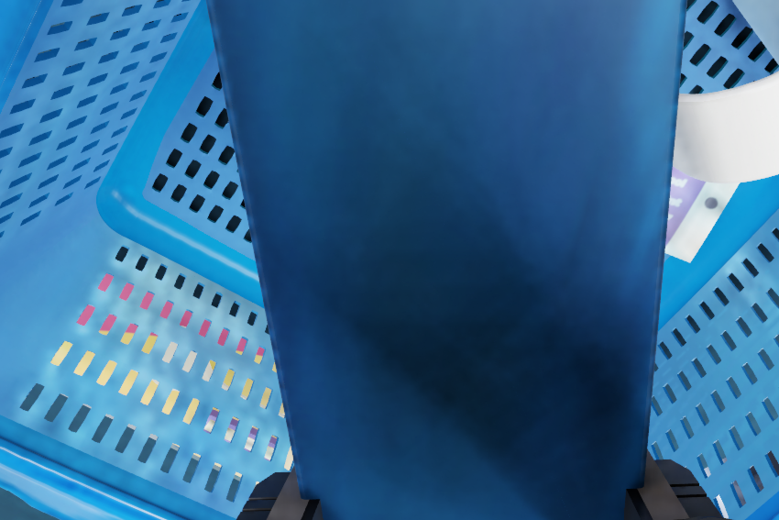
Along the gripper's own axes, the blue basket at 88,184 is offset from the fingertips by 126 mm left, 46 mm up and 140 mm forward.
